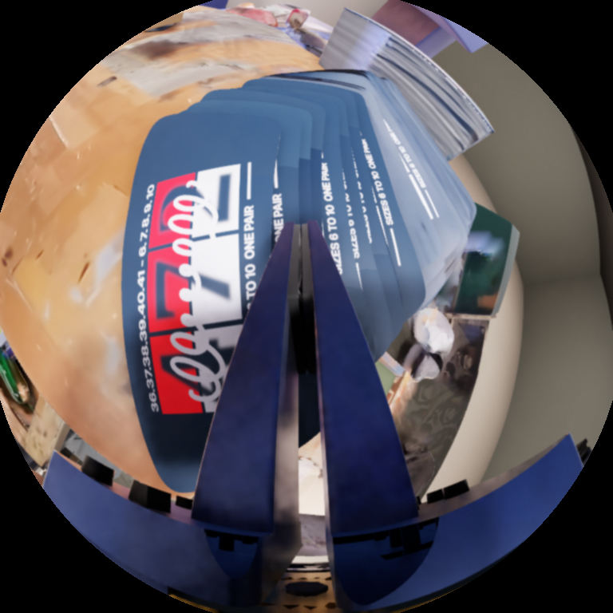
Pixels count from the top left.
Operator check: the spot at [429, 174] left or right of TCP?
right
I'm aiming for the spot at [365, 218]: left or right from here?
right
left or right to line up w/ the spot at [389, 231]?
right
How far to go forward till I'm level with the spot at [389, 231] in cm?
3.9 cm
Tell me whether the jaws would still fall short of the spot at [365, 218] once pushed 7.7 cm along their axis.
no
